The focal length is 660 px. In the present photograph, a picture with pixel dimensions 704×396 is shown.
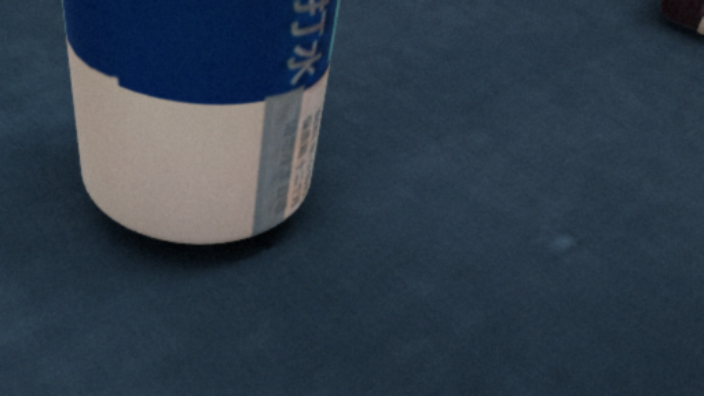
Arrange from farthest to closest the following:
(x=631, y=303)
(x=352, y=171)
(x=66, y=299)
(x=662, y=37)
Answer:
1. (x=662, y=37)
2. (x=352, y=171)
3. (x=631, y=303)
4. (x=66, y=299)

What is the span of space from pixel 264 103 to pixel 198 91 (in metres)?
0.016

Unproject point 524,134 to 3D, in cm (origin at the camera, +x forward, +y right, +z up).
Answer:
(26.4, 6.9, 2.5)

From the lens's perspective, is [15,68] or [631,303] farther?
[15,68]

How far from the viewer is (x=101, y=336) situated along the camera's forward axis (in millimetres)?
159

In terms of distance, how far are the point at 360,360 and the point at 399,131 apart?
10.8 cm

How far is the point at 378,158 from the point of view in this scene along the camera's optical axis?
9.22 inches

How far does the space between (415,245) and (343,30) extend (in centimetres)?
14.2

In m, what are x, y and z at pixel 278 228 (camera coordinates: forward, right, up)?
(0.198, -0.022, -0.009)

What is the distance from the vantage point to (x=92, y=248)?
0.589 feet

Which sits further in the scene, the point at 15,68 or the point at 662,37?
the point at 662,37

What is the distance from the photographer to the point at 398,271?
0.632 ft

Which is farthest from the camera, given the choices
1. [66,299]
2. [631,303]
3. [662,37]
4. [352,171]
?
[662,37]

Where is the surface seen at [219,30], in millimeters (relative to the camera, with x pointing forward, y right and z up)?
(136, -27, 34)

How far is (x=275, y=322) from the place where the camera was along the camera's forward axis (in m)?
0.171

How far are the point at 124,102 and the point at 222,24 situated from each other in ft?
0.102

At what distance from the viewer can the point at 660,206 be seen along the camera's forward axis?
0.790 feet

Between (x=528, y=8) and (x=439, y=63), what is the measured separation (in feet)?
0.333

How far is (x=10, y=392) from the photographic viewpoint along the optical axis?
0.144 meters

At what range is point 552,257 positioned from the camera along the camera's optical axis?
209 mm

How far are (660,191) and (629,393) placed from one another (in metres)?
0.103

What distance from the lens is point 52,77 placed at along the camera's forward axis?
0.783 ft

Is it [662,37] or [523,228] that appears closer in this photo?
[523,228]
